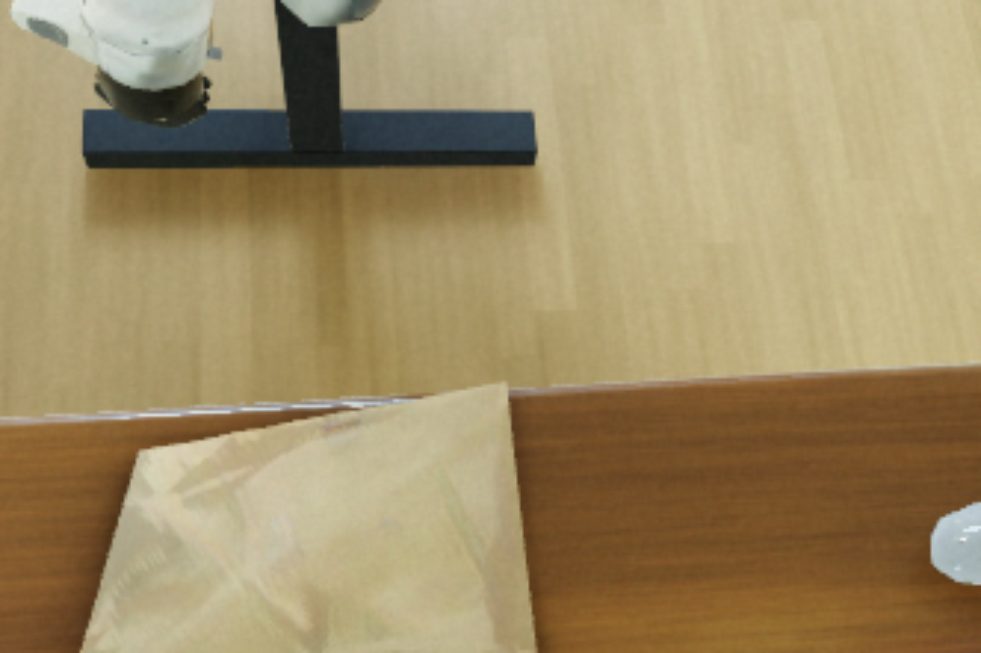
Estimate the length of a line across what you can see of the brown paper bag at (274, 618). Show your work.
Actual span ≈ 17.6 cm
Edge pixels: (83, 642), (528, 588)
Span in pixels = √((528 − 83)² + (642 − 588)²) = 448 px
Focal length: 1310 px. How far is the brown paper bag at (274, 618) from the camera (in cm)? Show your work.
Depth = focal length × actual span / span in pixels = 1310 × 17.6 / 448 = 51.5 cm
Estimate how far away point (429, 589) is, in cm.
55.1
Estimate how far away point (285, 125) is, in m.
1.771
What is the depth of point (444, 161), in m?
1.818
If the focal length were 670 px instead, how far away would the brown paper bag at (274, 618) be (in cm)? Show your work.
Depth = focal length × actual span / span in pixels = 670 × 17.6 / 448 = 26.3 cm
